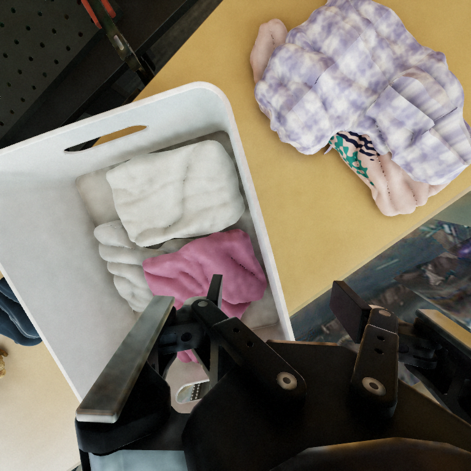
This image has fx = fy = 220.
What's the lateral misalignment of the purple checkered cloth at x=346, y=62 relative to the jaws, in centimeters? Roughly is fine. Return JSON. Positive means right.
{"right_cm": 10}

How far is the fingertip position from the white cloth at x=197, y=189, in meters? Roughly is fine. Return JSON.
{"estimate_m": 0.18}

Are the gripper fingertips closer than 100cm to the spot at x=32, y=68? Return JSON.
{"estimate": true}

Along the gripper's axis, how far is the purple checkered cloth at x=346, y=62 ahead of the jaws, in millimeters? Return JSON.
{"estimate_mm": 154}

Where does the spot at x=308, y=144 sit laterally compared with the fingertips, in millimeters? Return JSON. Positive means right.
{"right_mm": 65}

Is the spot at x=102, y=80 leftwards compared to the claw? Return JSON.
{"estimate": true}

